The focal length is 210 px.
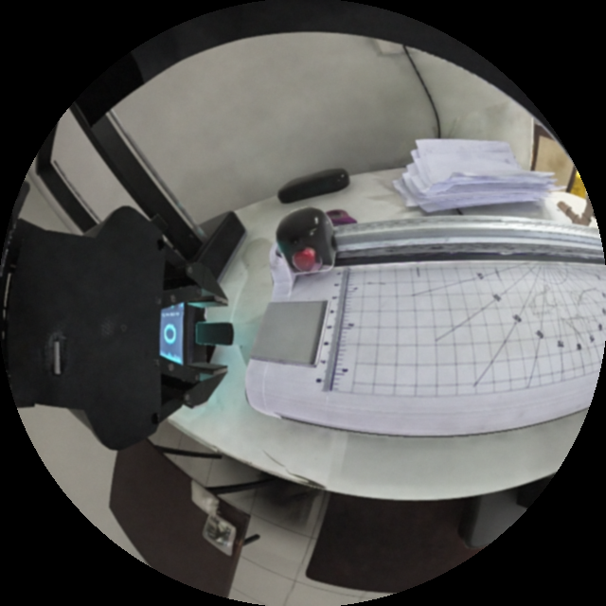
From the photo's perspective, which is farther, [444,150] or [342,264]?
[444,150]

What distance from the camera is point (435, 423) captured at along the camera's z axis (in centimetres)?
7.1

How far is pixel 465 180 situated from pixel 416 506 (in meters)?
1.245

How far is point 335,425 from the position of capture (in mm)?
95

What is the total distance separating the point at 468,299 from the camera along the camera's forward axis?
0.091 metres

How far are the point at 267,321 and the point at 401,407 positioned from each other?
0.095 meters

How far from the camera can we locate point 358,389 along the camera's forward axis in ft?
0.301

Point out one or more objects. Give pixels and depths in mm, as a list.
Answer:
- stacked sheets [496, 177]: 146 mm

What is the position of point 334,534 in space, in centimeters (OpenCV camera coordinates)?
(16.3, 118.7, 59.3)

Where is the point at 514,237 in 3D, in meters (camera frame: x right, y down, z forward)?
(0.134, -0.042, 0.080)

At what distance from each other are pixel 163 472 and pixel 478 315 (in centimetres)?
86.9

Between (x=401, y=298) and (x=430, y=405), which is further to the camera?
(x=401, y=298)

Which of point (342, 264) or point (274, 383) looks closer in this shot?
point (274, 383)

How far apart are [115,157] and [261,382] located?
322 mm

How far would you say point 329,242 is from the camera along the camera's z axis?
0.132 meters

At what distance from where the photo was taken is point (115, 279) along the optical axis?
0.161ft

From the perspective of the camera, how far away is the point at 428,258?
11.4cm

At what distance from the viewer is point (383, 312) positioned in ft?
0.361
